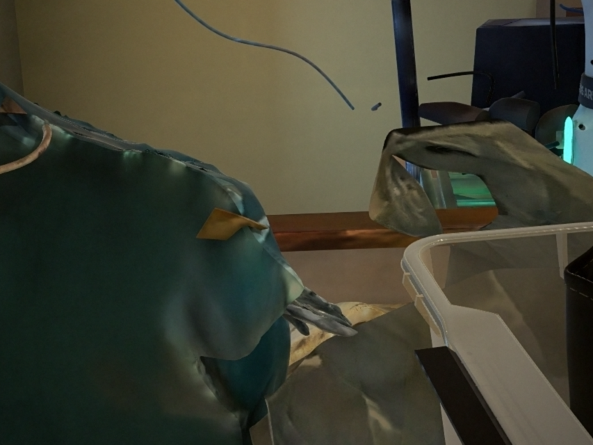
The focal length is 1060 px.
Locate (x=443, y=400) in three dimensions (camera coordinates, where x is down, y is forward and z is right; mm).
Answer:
(80, 476, 66)

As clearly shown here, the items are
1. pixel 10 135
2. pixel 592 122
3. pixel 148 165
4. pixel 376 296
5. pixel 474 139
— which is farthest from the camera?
pixel 592 122

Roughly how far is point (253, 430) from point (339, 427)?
9.0cm

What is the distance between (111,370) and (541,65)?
908 millimetres

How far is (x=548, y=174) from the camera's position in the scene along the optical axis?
64.9 centimetres

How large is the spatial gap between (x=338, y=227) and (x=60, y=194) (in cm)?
38.3

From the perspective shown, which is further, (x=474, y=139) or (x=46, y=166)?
(x=46, y=166)

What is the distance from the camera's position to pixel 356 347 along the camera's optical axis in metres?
0.678

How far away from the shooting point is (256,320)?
637 millimetres

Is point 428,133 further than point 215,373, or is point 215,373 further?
point 215,373

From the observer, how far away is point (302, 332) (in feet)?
2.203

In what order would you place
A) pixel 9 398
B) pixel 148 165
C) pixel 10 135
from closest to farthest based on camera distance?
pixel 148 165 → pixel 10 135 → pixel 9 398

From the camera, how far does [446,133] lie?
64.6cm

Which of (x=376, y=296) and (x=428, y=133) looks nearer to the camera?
(x=428, y=133)

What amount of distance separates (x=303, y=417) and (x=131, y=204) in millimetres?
187

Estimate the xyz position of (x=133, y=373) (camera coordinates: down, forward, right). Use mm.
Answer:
(108, 760, -116)

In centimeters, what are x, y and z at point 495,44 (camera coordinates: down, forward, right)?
(-24.6, 146.8, 27.4)

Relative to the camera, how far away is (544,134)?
1399 mm

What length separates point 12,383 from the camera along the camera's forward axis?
0.818 meters

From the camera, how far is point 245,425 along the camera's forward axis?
2.515ft

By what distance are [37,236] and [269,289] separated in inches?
9.26

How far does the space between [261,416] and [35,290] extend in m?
0.194

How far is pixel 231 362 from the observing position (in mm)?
761
